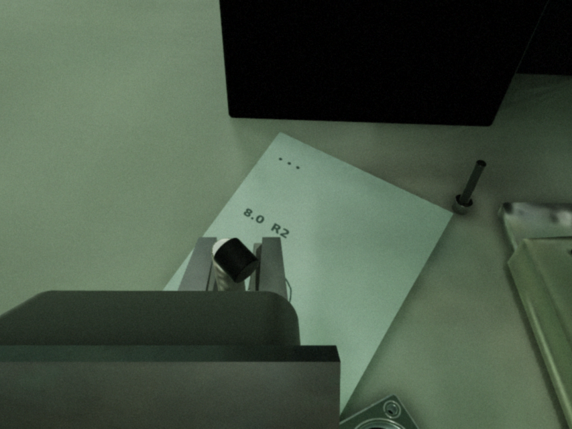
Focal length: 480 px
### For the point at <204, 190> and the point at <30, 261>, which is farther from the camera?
point at <204, 190>

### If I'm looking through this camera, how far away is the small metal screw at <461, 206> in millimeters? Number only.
301

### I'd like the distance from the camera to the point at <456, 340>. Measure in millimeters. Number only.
250

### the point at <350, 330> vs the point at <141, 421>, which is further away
point at <350, 330>

